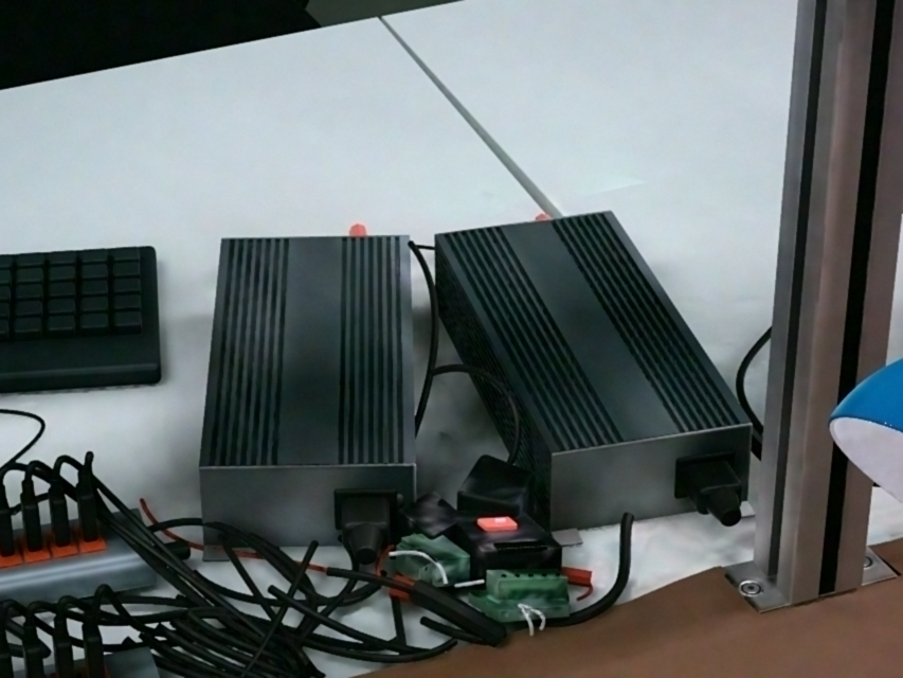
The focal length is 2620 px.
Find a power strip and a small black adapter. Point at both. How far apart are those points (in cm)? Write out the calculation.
Power strip: pixel (141, 661), depth: about 123.2 cm
Small black adapter: pixel (499, 533), depth: about 130.5 cm
Offset in the image plane: about 18.0 cm
Depth offset = 130.5 - 123.2 = 7.3 cm
Distance = sqrt(offset in the image plane^2 + depth offset^2) = sqrt(18.0^2 + 7.3^2) = 19.4 cm
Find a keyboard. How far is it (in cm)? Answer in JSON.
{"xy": [29, 346], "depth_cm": 149.0}
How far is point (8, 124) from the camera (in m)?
1.761
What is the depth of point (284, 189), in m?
1.675
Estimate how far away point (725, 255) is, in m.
1.590
